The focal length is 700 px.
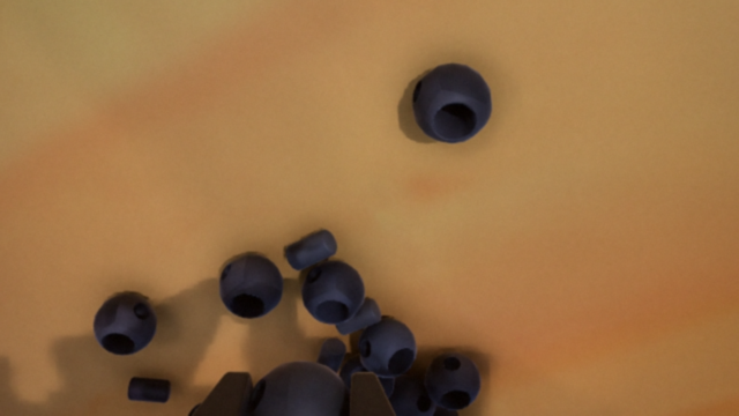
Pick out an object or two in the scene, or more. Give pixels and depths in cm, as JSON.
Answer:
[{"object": "black bead", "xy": [437, 96], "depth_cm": 15.1}, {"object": "small black cylinder", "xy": [150, 394], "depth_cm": 23.6}]

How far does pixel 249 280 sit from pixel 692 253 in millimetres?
125

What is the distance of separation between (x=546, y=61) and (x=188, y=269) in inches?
4.60

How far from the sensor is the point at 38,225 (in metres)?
0.197

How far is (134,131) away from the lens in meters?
0.176

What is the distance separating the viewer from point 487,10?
15.4 cm

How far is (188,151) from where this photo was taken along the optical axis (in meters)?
0.180

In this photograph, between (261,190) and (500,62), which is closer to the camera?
(500,62)

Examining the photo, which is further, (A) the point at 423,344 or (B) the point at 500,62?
(A) the point at 423,344

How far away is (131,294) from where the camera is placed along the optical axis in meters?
0.215

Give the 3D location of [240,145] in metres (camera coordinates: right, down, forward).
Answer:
(-0.033, -0.016, 0.178)

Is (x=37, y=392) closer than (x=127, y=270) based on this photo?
No

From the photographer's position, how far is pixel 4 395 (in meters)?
0.250

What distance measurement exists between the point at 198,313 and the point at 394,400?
6.8 centimetres

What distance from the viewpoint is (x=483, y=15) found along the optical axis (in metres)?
0.155

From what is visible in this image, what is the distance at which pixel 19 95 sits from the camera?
0.169 m

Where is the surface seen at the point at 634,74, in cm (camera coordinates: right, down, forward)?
(6.2, -3.1, 16.3)

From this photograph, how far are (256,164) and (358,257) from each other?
0.042 m
